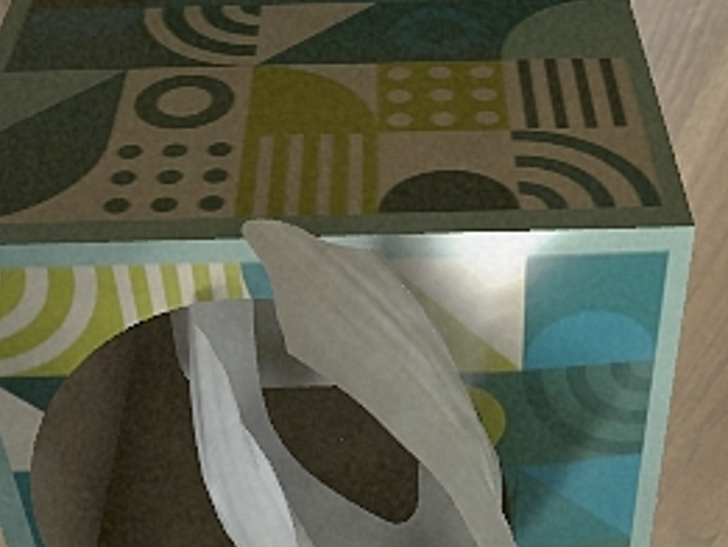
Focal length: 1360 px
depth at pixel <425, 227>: 7.4 in
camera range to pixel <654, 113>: 8.2 in
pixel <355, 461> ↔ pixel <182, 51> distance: 4.4 in
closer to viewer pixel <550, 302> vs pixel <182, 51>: pixel <550, 302>
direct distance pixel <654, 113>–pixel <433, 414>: 2.4 in
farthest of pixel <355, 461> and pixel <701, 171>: pixel <701, 171>
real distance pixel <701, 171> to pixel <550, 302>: 10.3 in
